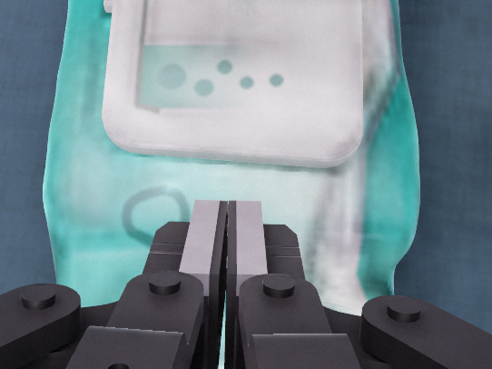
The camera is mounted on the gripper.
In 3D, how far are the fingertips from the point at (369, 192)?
5.2 cm
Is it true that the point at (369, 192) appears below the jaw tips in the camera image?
no
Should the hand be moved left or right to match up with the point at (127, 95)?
left
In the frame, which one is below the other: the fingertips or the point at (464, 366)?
the point at (464, 366)
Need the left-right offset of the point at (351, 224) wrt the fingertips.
3.0 cm right
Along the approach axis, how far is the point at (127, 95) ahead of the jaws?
4.7 cm
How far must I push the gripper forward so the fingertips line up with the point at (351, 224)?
3.3 cm
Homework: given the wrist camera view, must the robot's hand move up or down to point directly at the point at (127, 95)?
up
